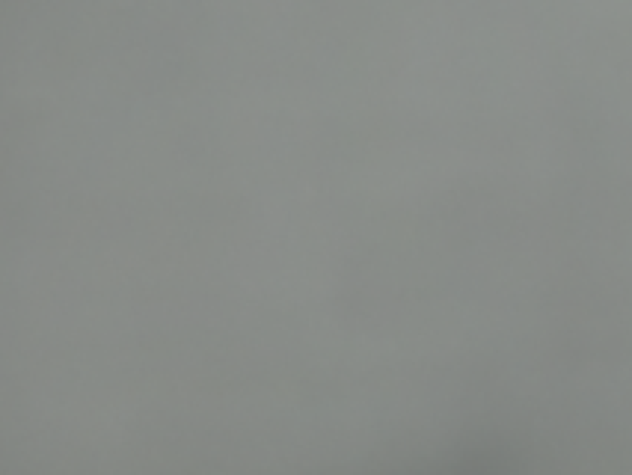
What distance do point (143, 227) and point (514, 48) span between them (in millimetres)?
40

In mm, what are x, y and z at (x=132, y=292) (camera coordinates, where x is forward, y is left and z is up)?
(739, 18, -5)

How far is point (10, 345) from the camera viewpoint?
2.434 ft

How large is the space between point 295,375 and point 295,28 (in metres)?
0.043

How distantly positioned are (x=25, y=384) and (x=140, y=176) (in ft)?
0.091

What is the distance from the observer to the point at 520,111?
72.8 cm

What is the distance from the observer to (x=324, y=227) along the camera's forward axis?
0.735 metres

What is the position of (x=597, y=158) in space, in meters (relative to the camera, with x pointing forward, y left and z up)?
(0.732, -0.027, 0.007)

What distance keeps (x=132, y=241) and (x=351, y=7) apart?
3.4 centimetres

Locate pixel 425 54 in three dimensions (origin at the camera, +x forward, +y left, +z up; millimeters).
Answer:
(722, -10, 17)

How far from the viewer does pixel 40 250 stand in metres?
0.735

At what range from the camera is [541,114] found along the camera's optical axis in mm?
728

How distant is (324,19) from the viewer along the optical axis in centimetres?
71.9

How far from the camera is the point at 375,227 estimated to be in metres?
0.735

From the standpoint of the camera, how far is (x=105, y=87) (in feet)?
2.370

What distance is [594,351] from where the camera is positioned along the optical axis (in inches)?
29.42
